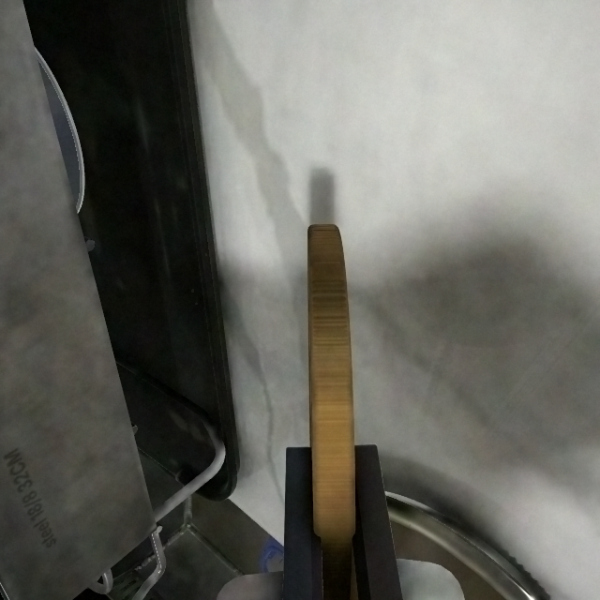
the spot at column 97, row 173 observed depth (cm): 29.0
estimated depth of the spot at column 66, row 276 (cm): 19.3
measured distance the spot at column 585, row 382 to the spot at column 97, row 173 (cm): 22.6
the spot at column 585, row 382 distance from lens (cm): 17.8
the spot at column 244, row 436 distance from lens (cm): 32.6
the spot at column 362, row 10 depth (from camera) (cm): 17.0
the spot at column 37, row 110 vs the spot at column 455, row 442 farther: spot at column 455, row 442
